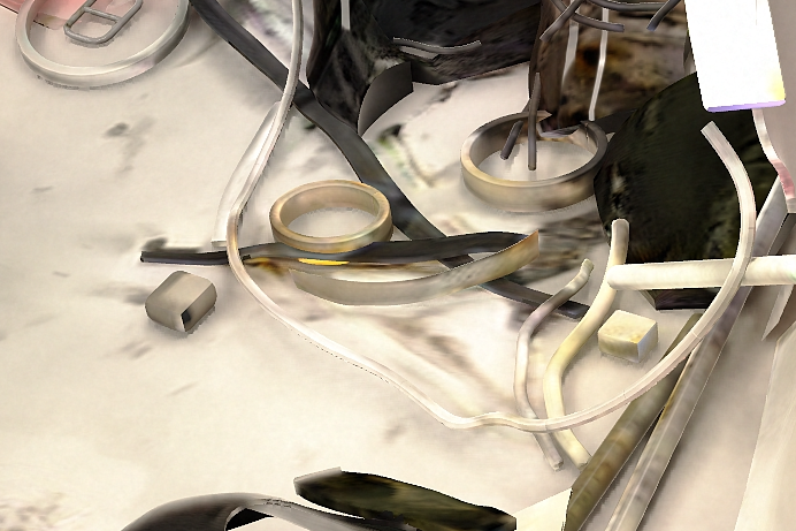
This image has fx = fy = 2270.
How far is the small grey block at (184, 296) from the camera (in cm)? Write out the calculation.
Real size ≈ 2.4 cm
Edge pixels: (157, 324), (204, 277)
Size in pixels = √((204 − 157)² + (324 − 277)²) = 66 px
Depth = focal length × real size / size in pixels = 2270 × 2.4 / 66 = 82.5 cm
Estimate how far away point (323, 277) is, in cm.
83.3
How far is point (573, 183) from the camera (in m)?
0.855
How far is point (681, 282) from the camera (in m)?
0.711
